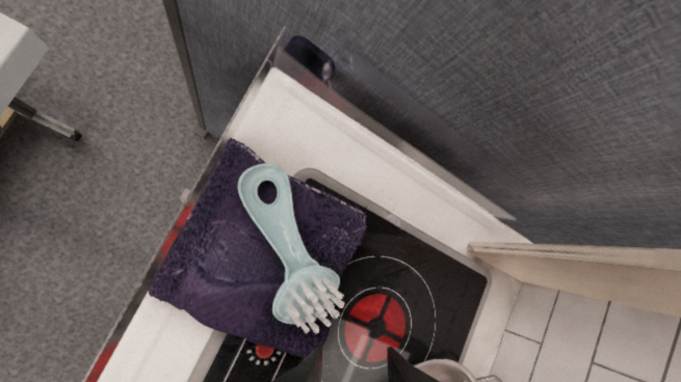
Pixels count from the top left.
Input: Quick one: is the light blue brush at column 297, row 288 leftward of the tool tip?
A: Yes B: No
Output: A
Input: fingertips to point column 324, row 36 under 10 centimetres?
A: No B: Yes
Output: A
Input: Determine whether point column 621, row 111 or point column 426, row 191 is closer to the gripper's fingertip.
A: point column 426, row 191 B: point column 621, row 111
Output: A
Input: Which one, up or down in the camera frame, makes the tool point straight at the light blue brush?
A: down B: up
Output: B
